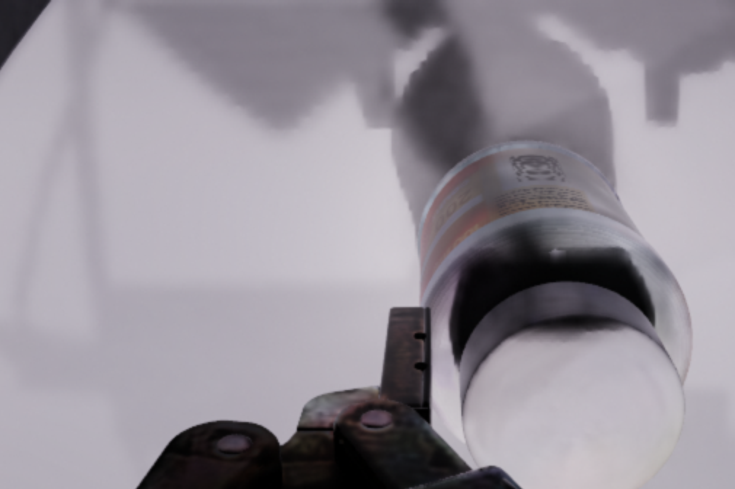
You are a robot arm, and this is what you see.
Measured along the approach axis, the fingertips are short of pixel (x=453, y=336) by 0.006 meters.
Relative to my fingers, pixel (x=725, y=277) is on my right.
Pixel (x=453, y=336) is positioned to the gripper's left.
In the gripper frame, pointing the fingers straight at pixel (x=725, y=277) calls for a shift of 0.051 meters to the right and 0.019 meters down.
